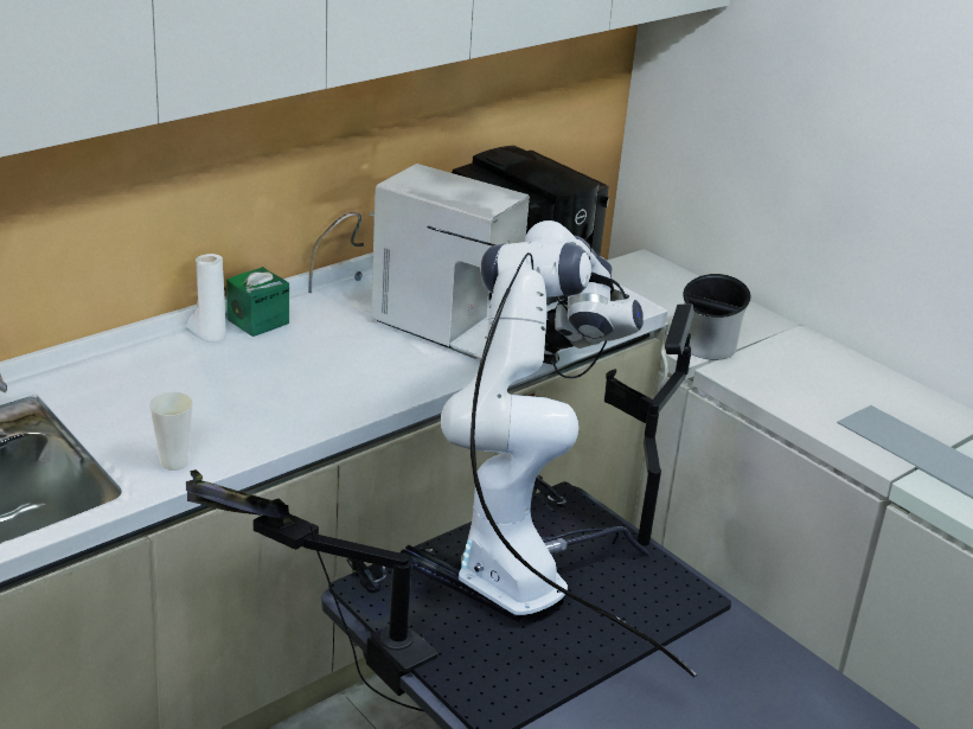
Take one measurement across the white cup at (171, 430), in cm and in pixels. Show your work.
Real size ≈ 16.2 cm
Edges: (171, 392), (171, 470)
Size in the image = 470 - 392 = 78 px
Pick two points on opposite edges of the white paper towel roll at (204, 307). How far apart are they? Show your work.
Real size ≈ 22.0 cm
Edges: (203, 255), (206, 342)
Size in the image = √((206 - 203)² + (342 - 255)²) = 87 px
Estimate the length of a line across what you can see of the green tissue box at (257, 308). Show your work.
Real size ≈ 17.3 cm
Edges: (257, 269), (257, 335)
Size in the image = 335 - 269 = 66 px
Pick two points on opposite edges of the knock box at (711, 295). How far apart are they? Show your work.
Real size ≈ 17.5 cm
Edges: (682, 295), (751, 295)
Size in the image = 751 - 682 = 69 px
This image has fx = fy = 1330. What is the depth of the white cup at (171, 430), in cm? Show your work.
Depth = focal length · real size / size in the image = 1330 · 16.2 / 78 = 276.2 cm
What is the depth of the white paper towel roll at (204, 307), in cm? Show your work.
Depth = focal length · real size / size in the image = 1330 · 22.0 / 87 = 336.3 cm
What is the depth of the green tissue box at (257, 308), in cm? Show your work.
Depth = focal length · real size / size in the image = 1330 · 17.3 / 66 = 348.6 cm
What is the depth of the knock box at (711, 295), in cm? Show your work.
Depth = focal length · real size / size in the image = 1330 · 17.5 / 69 = 337.3 cm
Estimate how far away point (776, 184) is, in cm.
362.9
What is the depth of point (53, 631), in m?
2.644
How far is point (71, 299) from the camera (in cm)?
309.5
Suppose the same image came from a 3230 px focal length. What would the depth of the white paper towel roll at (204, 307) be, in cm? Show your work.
Depth = focal length · real size / size in the image = 3230 · 22.0 / 87 = 816.8 cm
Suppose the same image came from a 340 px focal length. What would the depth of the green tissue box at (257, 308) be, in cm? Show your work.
Depth = focal length · real size / size in the image = 340 · 17.3 / 66 = 89.1 cm
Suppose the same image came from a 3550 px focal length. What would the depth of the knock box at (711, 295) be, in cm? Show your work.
Depth = focal length · real size / size in the image = 3550 · 17.5 / 69 = 900.4 cm
